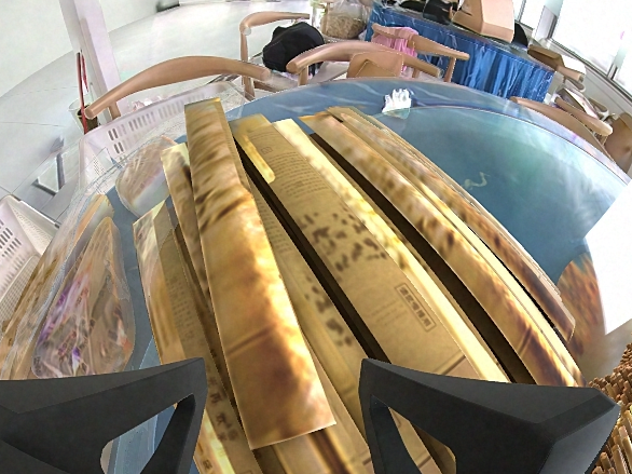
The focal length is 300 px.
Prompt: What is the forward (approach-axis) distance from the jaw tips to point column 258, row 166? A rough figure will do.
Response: 11 cm

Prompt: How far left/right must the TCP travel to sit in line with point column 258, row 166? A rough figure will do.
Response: 2 cm left

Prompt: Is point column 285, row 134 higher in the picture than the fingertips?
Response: yes

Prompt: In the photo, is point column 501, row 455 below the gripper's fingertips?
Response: yes

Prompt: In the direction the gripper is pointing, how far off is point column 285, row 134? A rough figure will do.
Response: 14 cm

